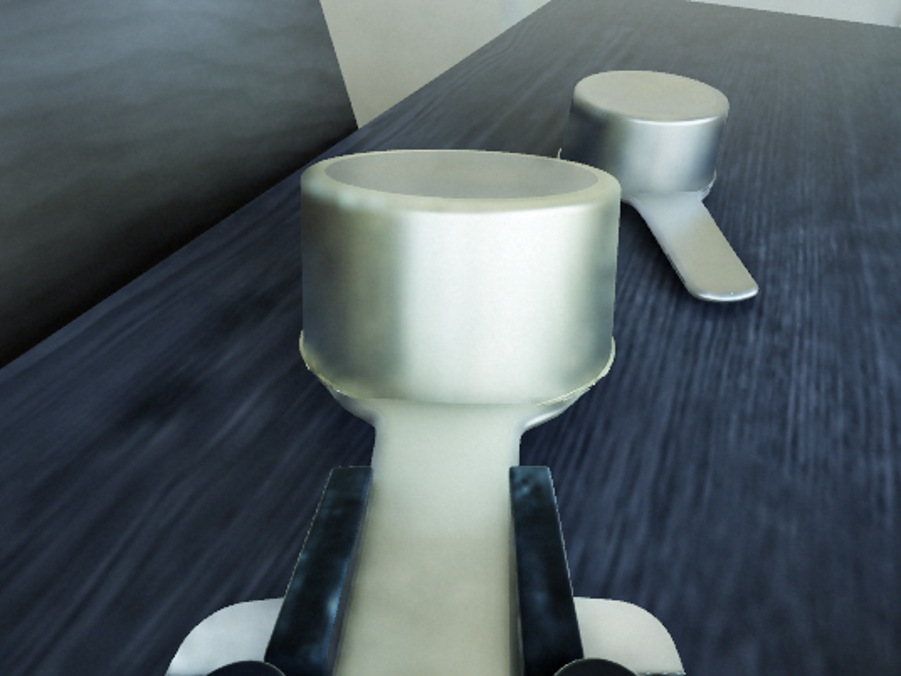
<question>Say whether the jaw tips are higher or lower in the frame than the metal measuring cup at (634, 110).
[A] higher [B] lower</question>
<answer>B</answer>
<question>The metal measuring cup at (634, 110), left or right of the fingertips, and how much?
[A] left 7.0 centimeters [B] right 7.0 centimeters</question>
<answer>B</answer>
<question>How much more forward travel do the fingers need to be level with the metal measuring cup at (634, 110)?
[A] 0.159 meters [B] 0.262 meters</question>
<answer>A</answer>
